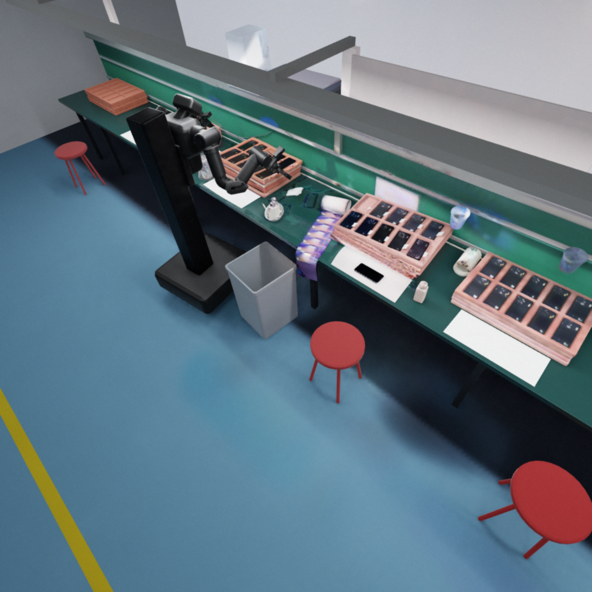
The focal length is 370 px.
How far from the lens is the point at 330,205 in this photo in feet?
7.942

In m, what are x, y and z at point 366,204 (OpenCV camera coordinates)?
(0.450, -0.579, 2.344)

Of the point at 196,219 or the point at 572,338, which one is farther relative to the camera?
the point at 196,219

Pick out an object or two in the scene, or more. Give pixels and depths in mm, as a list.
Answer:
- tray [522,324]: 1723 mm
- phone [576,311]: 1758 mm
- grey container [270,279]: 2899 mm
- red stool [329,341]: 2171 mm

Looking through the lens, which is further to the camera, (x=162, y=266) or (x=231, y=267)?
(x=162, y=266)

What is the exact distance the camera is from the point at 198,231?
2637 millimetres

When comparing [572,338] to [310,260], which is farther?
[310,260]

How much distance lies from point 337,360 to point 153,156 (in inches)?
61.17

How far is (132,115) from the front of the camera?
202.1 cm

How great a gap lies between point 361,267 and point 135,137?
146.6 cm

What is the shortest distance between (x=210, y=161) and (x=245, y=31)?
975 millimetres

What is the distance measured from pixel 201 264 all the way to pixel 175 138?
947 mm

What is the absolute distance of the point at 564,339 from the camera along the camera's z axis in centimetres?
166.3

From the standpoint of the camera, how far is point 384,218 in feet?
7.306

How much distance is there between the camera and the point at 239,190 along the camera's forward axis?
229.6 centimetres

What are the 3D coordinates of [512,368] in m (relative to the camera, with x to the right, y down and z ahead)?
(0.984, 0.331, 1.683)

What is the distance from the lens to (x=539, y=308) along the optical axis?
1.778m

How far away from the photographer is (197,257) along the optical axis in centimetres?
274.2
